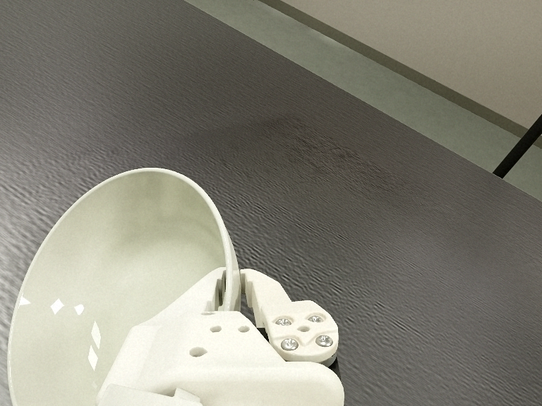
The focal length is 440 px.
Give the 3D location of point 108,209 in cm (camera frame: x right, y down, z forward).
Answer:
(-9.2, 0.4, 25.2)

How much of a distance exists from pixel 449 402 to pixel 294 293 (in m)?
0.13

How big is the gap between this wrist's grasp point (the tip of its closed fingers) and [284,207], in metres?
0.19

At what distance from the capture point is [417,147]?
540 millimetres

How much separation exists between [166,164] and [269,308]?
276mm

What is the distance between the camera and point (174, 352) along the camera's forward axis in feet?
0.40

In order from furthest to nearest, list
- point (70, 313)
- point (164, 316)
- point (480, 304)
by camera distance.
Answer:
point (480, 304)
point (70, 313)
point (164, 316)

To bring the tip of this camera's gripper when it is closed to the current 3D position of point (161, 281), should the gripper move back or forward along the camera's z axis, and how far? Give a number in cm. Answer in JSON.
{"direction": "forward", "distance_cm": 4.0}

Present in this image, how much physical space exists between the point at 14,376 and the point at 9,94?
279 millimetres

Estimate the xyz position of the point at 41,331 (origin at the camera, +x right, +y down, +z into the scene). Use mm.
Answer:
(-124, 70, 240)

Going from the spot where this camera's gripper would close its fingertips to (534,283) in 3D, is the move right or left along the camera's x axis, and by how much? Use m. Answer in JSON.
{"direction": "right", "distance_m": 0.255}

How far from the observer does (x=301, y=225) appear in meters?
0.39

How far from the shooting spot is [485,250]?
1.435 ft

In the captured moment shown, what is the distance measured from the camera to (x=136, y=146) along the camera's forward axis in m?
0.40

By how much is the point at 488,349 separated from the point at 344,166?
0.21 metres

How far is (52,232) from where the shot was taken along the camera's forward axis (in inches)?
9.73

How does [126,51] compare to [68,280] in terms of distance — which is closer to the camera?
[68,280]

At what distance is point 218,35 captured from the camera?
1.960 ft

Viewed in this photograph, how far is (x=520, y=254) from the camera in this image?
44.9 cm

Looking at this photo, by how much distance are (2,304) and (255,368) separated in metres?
0.22

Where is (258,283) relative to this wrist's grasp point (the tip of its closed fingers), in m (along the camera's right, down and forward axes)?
(-0.002, 0.001, -0.025)

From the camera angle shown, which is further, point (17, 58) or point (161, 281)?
point (17, 58)

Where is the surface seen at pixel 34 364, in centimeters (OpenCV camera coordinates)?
(-12.2, 8.3, 23.0)

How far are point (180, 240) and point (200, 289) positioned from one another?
7.6 centimetres

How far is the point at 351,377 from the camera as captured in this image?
0.30 metres

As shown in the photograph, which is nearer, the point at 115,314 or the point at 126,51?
the point at 115,314

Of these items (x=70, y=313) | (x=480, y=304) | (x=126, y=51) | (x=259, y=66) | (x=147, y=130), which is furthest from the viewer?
(x=259, y=66)
